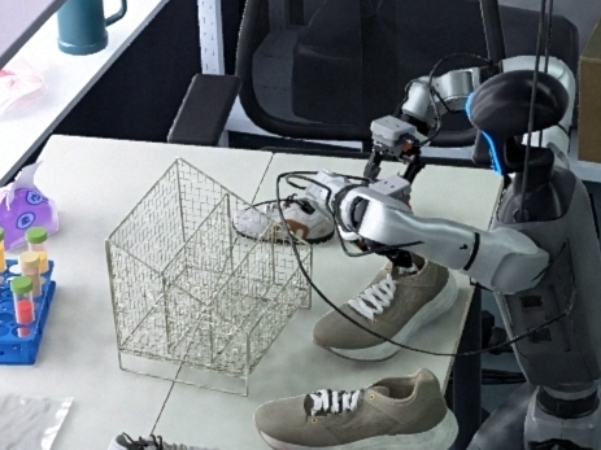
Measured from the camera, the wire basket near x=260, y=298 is 4.01 meters away.
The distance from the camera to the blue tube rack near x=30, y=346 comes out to 3.99 meters.
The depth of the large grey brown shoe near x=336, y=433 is 3.70 meters.
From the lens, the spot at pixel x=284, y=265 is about 4.04 meters away.
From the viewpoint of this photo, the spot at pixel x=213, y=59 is 5.56 meters away.
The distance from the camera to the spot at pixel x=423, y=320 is 4.00 meters.
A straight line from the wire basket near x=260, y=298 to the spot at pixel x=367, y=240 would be 0.46 meters long.
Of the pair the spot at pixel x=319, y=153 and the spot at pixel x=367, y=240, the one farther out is the spot at pixel x=319, y=153.
